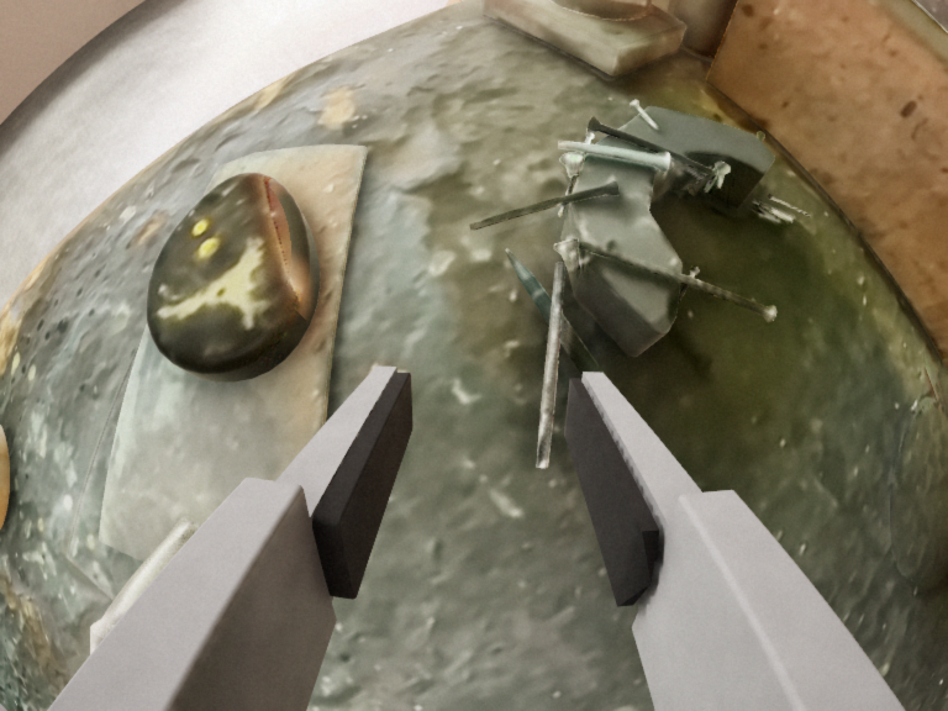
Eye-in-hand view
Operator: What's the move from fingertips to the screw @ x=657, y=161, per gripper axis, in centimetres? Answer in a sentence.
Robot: The three-part move needed to put the fingertips on the screw @ x=657, y=161 is 5.5 cm right, 5.7 cm up and 6.2 cm forward.
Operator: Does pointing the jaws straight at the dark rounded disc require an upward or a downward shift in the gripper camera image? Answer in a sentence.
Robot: In image space, the end effector points at the dark rounded disc after moving up.
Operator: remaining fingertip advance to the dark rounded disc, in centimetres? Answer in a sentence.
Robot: The axial distance from the jaws to the dark rounded disc is 4.7 cm.
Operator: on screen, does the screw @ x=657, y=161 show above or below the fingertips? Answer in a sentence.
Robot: The screw @ x=657, y=161 appears above the fingertips in the picture.
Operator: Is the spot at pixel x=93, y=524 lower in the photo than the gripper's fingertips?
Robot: Yes.
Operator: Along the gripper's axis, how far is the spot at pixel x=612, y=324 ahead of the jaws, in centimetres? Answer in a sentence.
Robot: To be level with the spot at pixel x=612, y=324, the gripper must still advance 4.9 cm.
